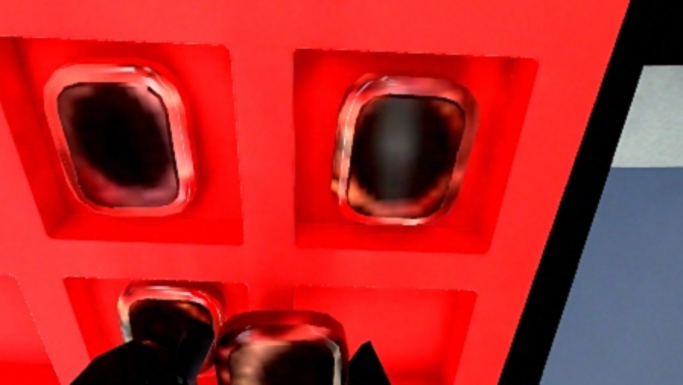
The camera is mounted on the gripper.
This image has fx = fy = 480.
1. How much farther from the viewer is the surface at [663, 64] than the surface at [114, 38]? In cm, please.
43.8 cm
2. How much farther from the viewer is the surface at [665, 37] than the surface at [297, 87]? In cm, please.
43.7 cm
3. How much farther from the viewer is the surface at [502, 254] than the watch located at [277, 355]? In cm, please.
2.1 cm
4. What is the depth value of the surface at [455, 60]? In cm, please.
11.6 cm
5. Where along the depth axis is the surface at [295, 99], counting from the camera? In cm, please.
11.8 cm
